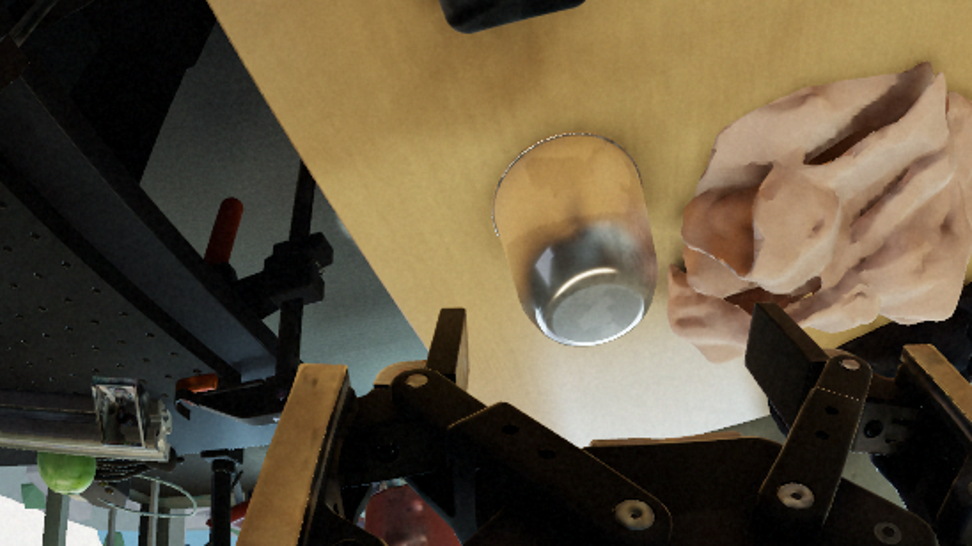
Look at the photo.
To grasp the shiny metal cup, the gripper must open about 0.062 m.
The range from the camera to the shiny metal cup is 0.217 m.
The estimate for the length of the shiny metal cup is 0.096 m.
